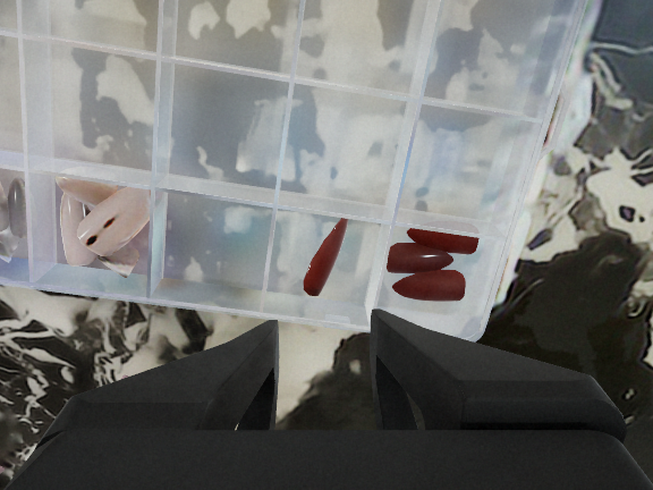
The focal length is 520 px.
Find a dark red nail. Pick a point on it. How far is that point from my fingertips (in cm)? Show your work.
Where the fingertips would meet: pixel (324, 335), depth ≈ 14.2 cm
Dark red nail: pixel (415, 285), depth ≈ 16.3 cm
Ahead = object depth - fingertip depth = 16.3 - 14.2 = 2.1 cm
Right of the fingertips ≈ 2.9 cm
Down from the fingertips ≈ -1.2 cm
Straight-line distance = √(ahead² + right² + down²) = √(2.1² + 2.9² + (-1.2)²) = 3.8 cm
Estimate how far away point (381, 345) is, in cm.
11.8
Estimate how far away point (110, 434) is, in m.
0.060
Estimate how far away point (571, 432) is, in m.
0.061
